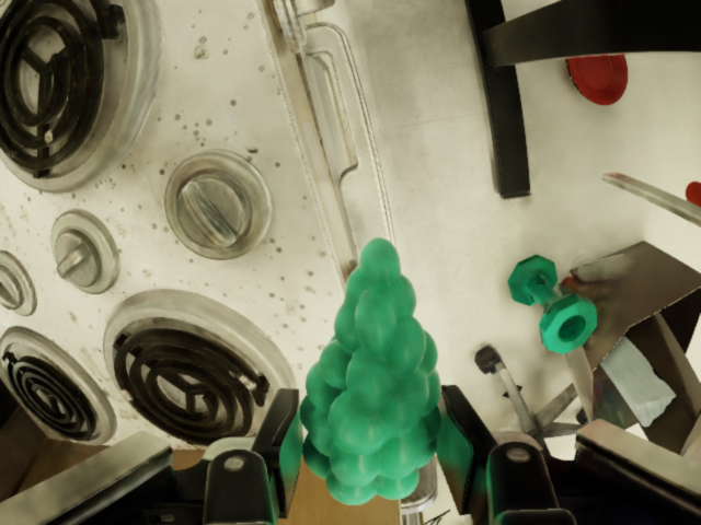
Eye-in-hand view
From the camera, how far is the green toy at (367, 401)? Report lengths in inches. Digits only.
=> 2.9
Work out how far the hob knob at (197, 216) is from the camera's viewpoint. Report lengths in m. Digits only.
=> 0.141
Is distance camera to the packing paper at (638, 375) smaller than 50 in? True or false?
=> true
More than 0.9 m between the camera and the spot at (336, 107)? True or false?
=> false
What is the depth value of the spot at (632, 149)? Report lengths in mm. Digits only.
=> 662
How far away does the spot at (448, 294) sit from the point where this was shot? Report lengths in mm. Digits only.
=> 839
